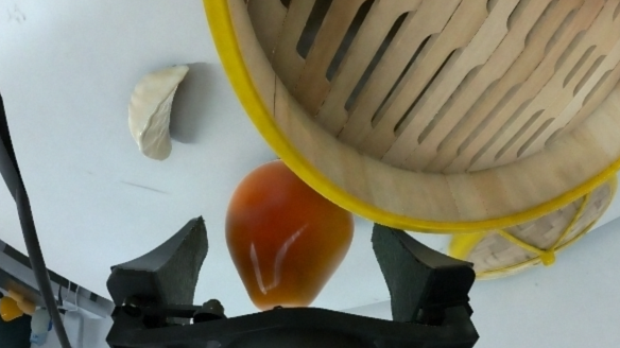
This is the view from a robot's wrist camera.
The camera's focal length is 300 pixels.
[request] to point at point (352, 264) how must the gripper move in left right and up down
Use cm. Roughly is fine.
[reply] 7 cm to the right and 11 cm down
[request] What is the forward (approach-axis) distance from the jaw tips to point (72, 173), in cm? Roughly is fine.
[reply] 4 cm
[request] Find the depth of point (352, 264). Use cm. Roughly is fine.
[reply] 31 cm
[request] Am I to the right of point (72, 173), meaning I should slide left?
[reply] yes
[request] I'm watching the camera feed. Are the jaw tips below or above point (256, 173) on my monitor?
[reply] below
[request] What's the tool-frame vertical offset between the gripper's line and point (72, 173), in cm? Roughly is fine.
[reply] 2 cm up
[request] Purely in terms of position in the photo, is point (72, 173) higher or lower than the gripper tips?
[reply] higher
